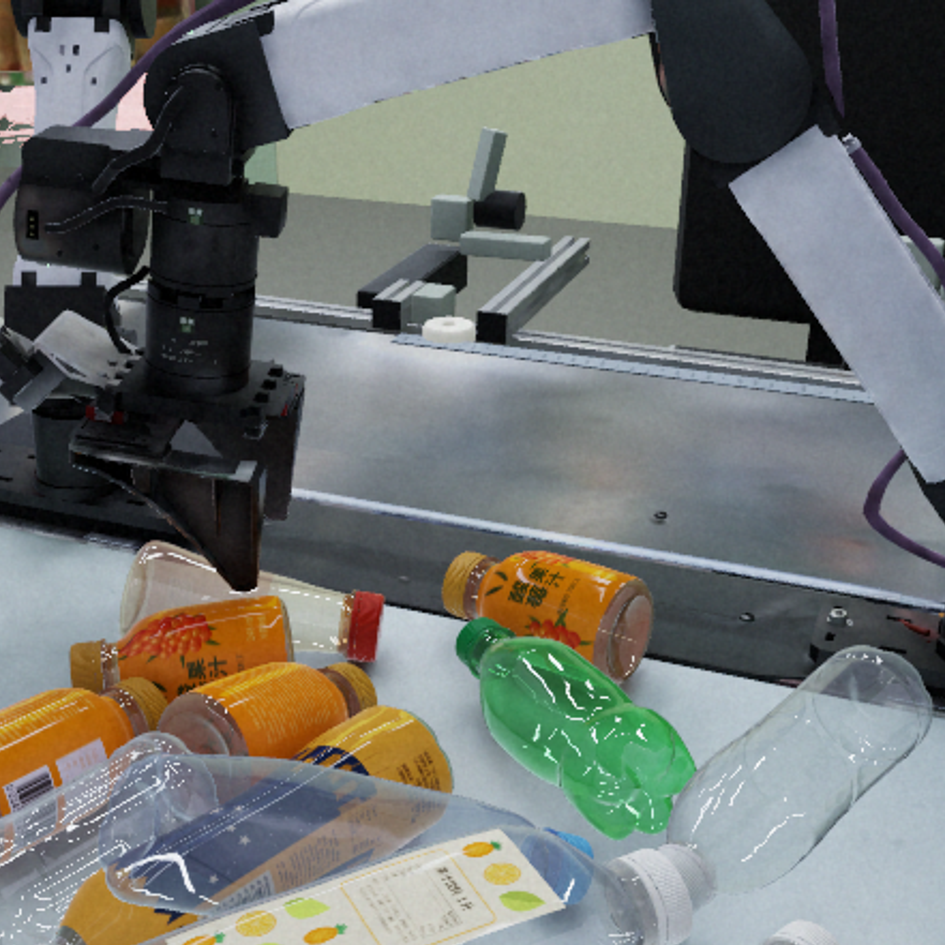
Question: More than 3.9 centimetres wide: is that true of the clear plastic bottle at <871, 729>? Return a boolean.
Answer: true

Question: Tell me the distance between the clear plastic bottle at <871, 729> and the green plastic bottle at <538, 706>. Reply in plain English.
Answer: The green plastic bottle at <538, 706> lies at a distance from the clear plastic bottle at <871, 729> of about 16 centimetres.

Question: depth of the green plastic bottle at <538, 706>
Reply in plain English.
Answer: The green plastic bottle at <538, 706> has a depth from the camera of 71 centimetres.

